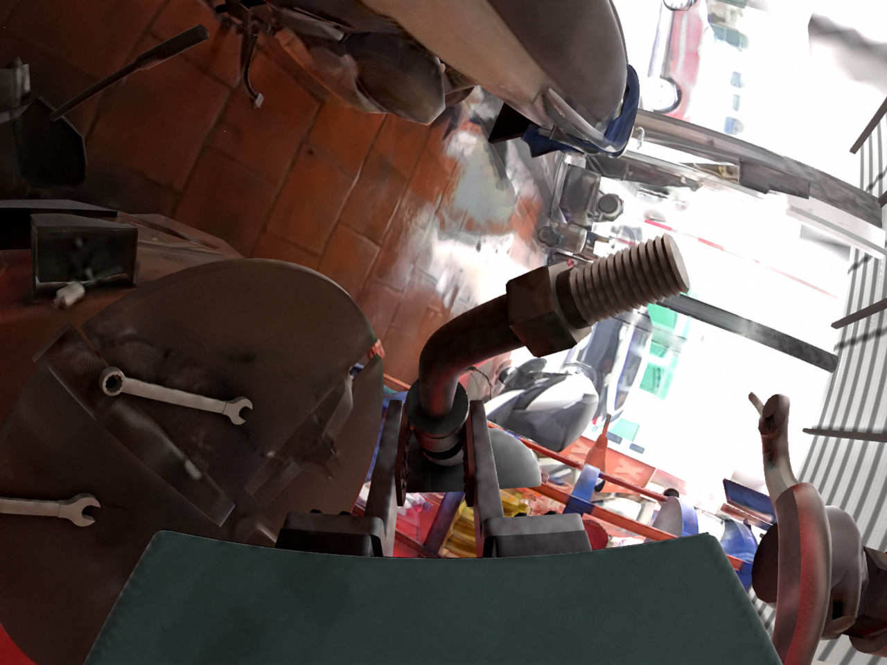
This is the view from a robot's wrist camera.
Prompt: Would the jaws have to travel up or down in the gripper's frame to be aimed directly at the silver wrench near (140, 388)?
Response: Down

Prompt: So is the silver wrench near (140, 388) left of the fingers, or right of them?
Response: Left

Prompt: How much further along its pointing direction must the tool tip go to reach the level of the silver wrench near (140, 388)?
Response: ~8.6 centimeters

